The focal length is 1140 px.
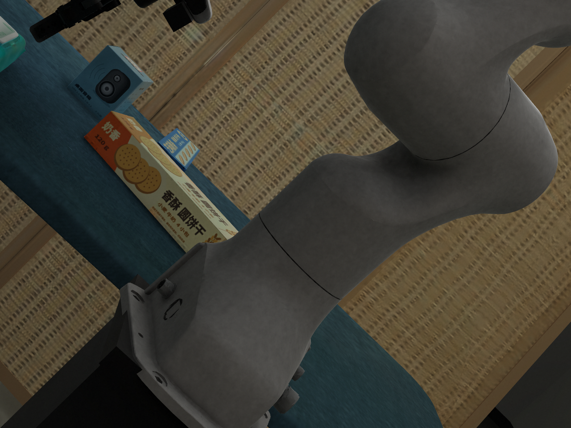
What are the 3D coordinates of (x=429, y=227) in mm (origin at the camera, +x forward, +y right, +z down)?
(1017, 128, 12)

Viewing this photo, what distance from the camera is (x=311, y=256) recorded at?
989 millimetres

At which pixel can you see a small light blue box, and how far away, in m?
(113,80), 1.577 m

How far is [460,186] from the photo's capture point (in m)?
1.00

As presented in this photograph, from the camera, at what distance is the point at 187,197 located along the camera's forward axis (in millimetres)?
1402

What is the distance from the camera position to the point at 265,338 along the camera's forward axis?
0.96 m

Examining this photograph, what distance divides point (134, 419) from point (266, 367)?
13.8cm

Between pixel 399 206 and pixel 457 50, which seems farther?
pixel 399 206

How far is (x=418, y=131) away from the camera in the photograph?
96.6 cm

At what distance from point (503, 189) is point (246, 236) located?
9.21 inches

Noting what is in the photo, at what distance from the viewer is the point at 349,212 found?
0.98 metres

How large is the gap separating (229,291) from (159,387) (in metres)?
0.11

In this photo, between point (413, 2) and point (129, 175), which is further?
point (129, 175)

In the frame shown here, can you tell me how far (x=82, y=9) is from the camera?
1.31 m

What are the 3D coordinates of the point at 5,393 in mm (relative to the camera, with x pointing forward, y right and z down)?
(2512, -617, 395)

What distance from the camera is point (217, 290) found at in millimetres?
968

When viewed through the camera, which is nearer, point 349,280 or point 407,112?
point 407,112

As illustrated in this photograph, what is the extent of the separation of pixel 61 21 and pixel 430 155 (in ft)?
1.81
